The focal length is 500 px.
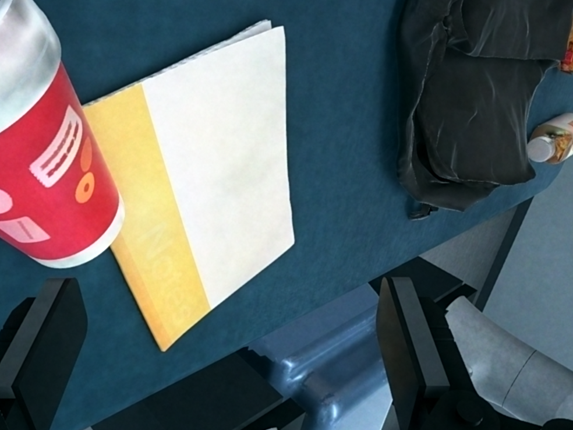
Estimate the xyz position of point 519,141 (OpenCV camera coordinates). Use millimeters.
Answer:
(278, -88, 605)

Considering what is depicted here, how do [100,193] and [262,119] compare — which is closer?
[100,193]

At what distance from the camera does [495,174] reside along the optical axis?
57.5 cm

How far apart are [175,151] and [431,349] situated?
223 millimetres

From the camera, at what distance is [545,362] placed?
2.672 ft

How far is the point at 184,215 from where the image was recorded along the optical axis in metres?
0.336

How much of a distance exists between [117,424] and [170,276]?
0.350m

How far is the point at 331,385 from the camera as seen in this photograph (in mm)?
708

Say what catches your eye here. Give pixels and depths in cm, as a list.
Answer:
- juice bottle (568, 135): 81.7 cm
- black backpack (505, 6): 50.2 cm

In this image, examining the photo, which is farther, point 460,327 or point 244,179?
point 460,327

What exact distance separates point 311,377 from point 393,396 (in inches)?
24.05

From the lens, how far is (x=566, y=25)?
1.955 feet

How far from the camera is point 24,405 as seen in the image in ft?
0.358

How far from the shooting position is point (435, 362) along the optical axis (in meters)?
0.115

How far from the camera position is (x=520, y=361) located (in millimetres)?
815

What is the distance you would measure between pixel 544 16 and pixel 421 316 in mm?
577

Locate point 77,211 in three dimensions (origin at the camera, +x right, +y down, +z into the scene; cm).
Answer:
(-9.0, -0.1, 21.1)

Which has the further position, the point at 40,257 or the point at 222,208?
the point at 222,208
